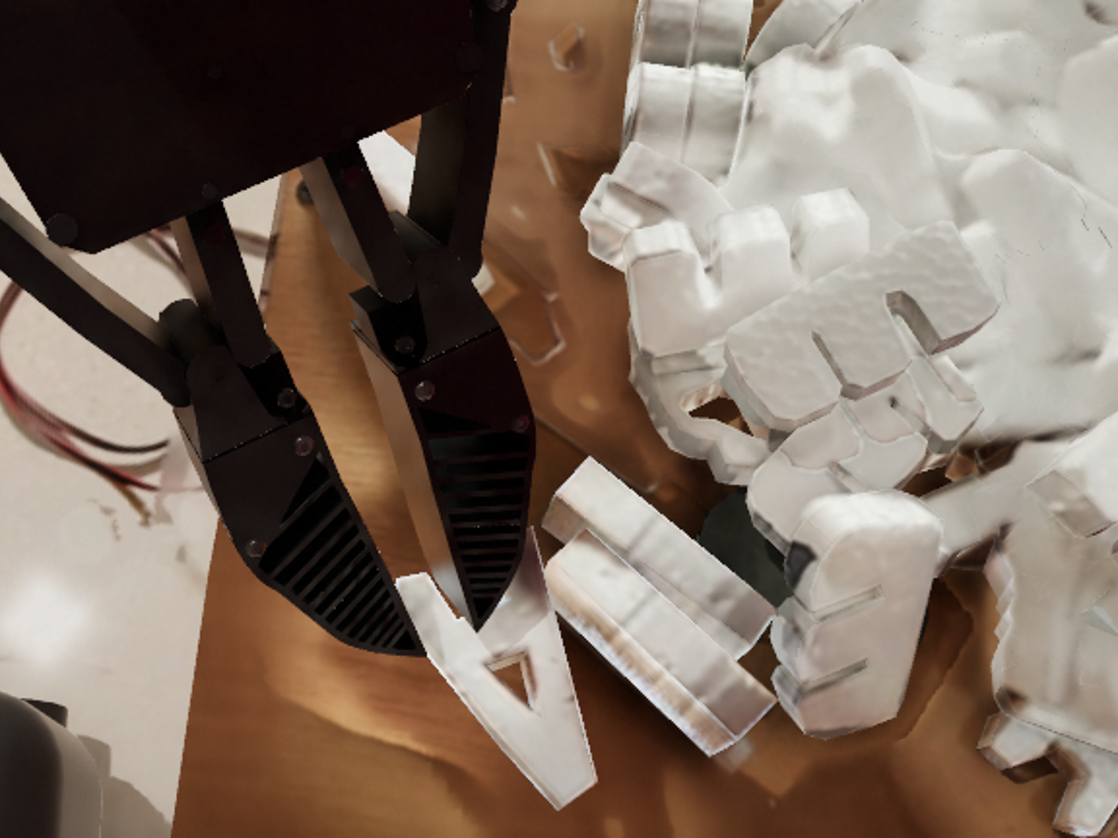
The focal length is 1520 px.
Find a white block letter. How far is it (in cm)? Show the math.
Location: (635, 646)
Edges: (553, 556), (748, 731)
Apparent size = sqrt((748 - 553)**2 + (731 - 556)**2) = 262 px
Actual size ~ 6.1 cm
Depth = focal length * actual size / apparent size = 1520 * 6.1 / 262 = 35.4 cm
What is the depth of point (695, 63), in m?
0.429
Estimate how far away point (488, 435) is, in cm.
30.4
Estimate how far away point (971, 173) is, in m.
0.381
